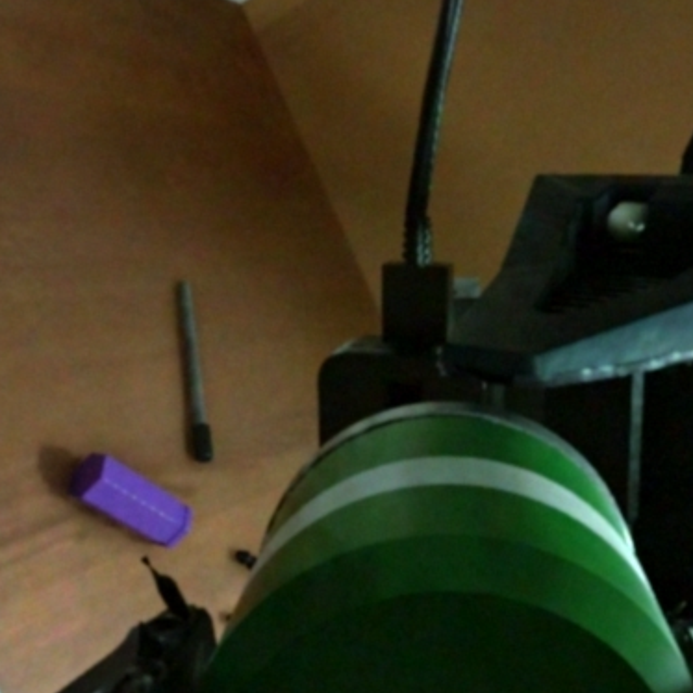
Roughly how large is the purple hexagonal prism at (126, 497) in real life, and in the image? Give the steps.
Real size ~ 6.8 cm
Opposite edges: (76, 468), (186, 532)
Apparent size = sqrt((186 - 76)**2 + (532 - 468)**2) = 127 px
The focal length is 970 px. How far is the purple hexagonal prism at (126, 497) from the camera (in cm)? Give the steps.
Distance = focal length * real size / apparent size = 970 * 6.8 / 127 = 51.9 cm
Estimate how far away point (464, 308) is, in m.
0.242
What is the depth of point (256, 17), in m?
0.925
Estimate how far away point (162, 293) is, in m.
0.642
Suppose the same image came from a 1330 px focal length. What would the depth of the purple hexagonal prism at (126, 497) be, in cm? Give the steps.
Distance = focal length * real size / apparent size = 1330 * 6.8 / 127 = 71.2 cm
